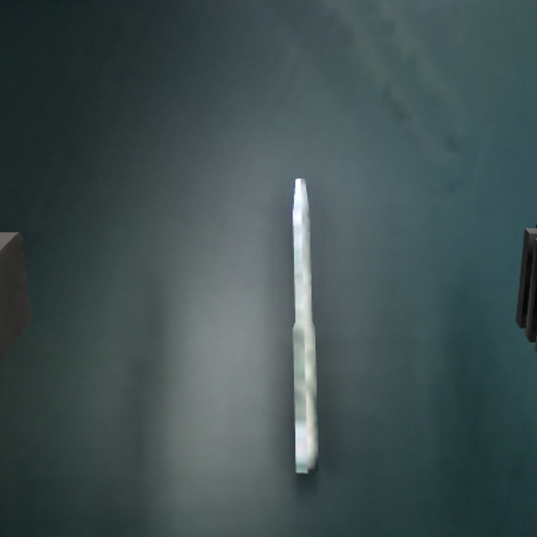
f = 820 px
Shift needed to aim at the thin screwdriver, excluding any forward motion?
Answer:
Right 0.7 centimetres / down 5.2 centimetres
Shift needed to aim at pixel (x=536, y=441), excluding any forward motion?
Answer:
Right 5.9 centimetres / down 6.7 centimetres
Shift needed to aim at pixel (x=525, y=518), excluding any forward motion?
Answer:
Right 5.5 centimetres / down 8.2 centimetres
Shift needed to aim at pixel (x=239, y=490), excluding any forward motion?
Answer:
Left 0.9 centimetres / down 7.6 centimetres
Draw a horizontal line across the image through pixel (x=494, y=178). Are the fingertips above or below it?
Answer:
Below
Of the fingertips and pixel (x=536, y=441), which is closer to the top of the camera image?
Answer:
The fingertips
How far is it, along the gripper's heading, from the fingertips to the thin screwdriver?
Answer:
Approx. 7.1 centimetres
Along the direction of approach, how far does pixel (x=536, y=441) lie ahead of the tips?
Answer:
Approx. 6.9 centimetres
